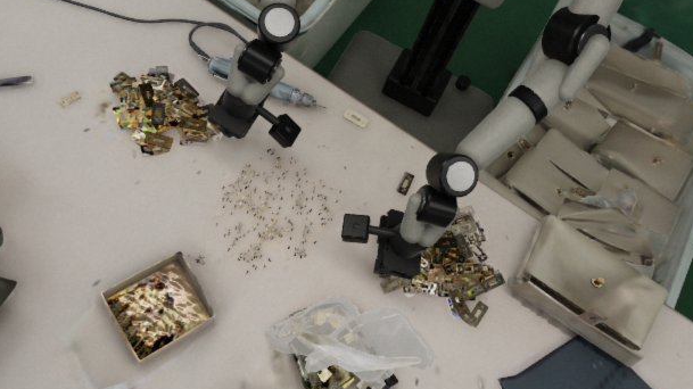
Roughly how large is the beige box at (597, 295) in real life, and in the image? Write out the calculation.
Real size ≈ 25.0 cm
Opposite edges: (528, 249), (650, 330)
Apparent size = √((650 − 528)² + (330 − 249)²) = 146 px
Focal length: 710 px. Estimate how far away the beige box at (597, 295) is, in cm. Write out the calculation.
Distance from the camera = focal length × real size / apparent size = 710 × 25.0 / 146 = 121.6 cm
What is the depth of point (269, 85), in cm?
110.4
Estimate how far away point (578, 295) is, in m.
1.230
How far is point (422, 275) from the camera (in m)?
1.242
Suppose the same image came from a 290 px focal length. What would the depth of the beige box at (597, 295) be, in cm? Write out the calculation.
Distance from the camera = focal length × real size / apparent size = 290 × 25.0 / 146 = 49.7 cm
